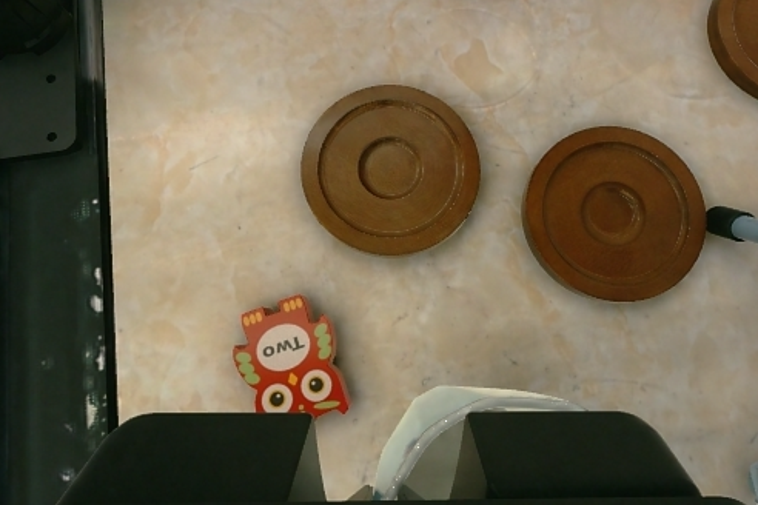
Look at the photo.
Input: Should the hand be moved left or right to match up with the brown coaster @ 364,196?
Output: Left
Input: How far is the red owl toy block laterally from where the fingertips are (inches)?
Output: Left 2.3 inches
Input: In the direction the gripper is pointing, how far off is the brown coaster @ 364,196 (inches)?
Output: Approximately 6.8 inches
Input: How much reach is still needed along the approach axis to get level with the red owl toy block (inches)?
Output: Approximately 4.7 inches
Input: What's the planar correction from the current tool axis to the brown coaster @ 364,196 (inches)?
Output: Left 0.5 inches, up 1.8 inches
